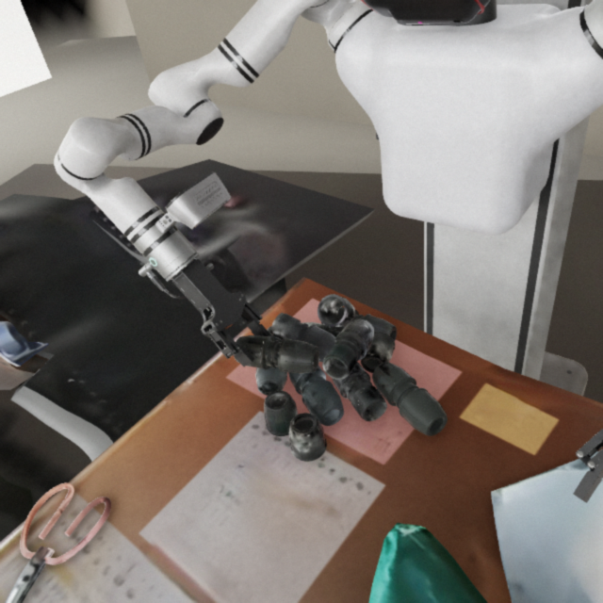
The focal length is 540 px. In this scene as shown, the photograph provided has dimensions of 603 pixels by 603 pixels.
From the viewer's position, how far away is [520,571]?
0.53m

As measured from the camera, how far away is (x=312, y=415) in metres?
0.67

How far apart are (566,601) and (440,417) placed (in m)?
0.22

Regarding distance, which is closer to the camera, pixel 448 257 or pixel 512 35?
pixel 512 35

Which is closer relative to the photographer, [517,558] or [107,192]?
[517,558]

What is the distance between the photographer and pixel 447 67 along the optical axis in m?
0.64

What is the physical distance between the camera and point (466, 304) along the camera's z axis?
3.518 ft

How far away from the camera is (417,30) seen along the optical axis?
66.5cm

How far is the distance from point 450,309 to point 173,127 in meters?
0.65

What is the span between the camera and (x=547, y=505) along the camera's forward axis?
0.58 metres

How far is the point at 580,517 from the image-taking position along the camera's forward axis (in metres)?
0.56

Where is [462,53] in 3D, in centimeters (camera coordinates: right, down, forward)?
(18.7, -28.9, 62.5)

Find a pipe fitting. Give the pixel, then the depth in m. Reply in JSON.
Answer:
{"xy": [356, 345], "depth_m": 0.705}

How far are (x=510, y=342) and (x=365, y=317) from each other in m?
0.42

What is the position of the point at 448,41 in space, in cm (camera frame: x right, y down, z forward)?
(17.3, -30.7, 63.6)

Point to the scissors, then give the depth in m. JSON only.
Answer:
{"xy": [27, 581], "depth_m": 0.592}

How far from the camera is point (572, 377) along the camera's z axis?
4.417ft

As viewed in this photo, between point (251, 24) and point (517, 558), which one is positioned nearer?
point (517, 558)

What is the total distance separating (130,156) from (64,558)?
0.50m
